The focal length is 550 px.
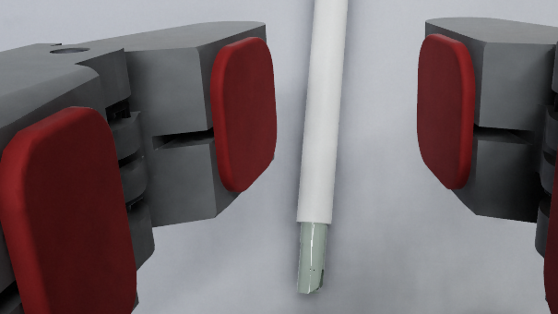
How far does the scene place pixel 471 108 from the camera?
0.334ft

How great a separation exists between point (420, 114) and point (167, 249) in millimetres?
109

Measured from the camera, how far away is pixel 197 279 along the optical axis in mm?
199

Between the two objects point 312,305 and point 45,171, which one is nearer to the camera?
point 45,171

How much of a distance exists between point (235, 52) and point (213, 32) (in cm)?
1.3

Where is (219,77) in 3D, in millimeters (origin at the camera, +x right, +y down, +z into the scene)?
(-11, -15, 107)

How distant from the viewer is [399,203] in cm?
20.7

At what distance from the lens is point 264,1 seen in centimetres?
21.3

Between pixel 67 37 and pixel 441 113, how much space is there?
0.145m

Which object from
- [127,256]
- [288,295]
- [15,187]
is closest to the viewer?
[15,187]

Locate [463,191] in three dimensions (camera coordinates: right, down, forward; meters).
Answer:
(0.038, 0.007, 0.111)

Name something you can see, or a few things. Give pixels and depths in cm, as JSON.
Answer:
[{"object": "white marker pen", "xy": [314, 240], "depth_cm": 19.2}]

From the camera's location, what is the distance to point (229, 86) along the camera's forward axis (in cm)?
11.0

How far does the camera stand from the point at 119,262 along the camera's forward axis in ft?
0.252

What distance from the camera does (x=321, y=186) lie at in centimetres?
19.3

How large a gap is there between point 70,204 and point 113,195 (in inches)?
0.41

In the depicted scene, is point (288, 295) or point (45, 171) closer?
point (45, 171)

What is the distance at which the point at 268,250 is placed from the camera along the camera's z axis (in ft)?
0.661
